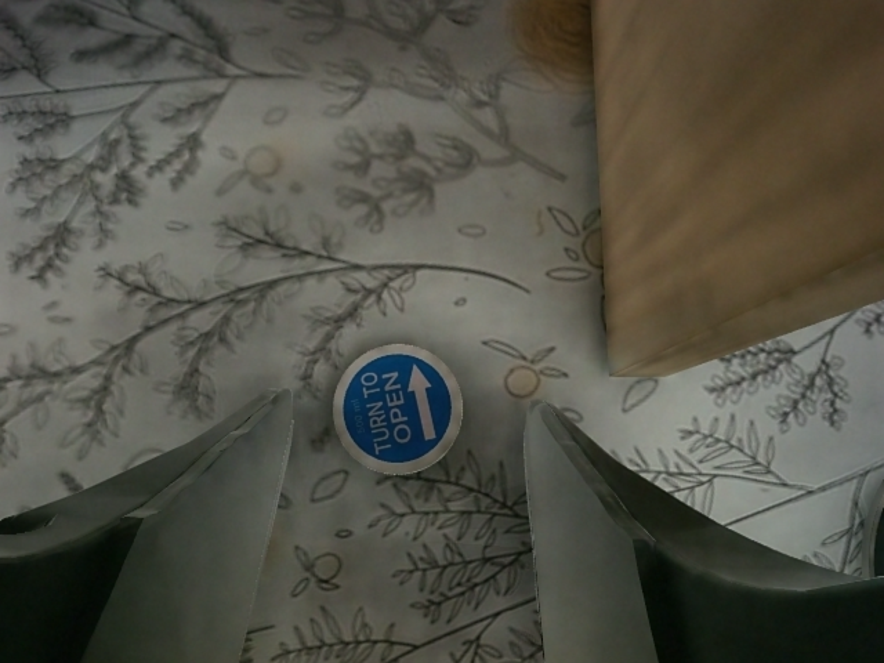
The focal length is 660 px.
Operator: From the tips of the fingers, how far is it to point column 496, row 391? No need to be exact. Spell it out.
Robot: three centimetres
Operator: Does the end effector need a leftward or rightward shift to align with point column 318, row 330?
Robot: left
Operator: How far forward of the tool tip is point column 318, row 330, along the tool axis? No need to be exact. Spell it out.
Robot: two centimetres
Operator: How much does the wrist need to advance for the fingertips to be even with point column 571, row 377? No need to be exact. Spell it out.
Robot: one centimetre
